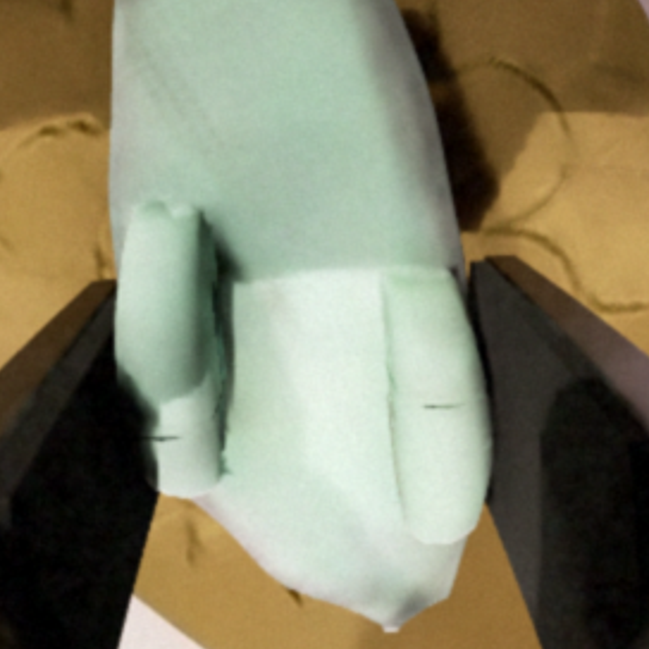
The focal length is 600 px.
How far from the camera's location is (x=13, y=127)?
9.8 centimetres

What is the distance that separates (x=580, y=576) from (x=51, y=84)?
109 millimetres

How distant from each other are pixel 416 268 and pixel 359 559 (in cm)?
4.3

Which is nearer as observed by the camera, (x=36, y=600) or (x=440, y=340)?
(x=36, y=600)

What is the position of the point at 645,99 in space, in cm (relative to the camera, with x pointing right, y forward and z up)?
(6.2, 10.0, 4.5)

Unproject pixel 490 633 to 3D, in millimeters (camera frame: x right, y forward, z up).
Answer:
(50, 153, -88)

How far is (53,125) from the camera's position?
0.098 m

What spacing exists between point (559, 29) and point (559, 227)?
0.039m

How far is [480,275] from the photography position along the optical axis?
64 millimetres

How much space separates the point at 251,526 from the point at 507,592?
103mm

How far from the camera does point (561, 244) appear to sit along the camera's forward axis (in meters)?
0.111

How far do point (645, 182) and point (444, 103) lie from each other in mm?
45

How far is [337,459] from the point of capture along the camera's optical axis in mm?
73

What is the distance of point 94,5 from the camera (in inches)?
3.56

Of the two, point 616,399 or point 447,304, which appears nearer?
point 616,399

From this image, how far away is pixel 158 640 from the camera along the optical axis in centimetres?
17.7

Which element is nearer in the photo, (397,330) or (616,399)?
(616,399)

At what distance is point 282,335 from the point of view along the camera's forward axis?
67 millimetres

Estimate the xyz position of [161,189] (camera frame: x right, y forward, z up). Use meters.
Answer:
(-0.017, 0.059, 0.014)

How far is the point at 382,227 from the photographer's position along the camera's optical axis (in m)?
0.063

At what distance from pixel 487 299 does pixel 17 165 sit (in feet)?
0.288
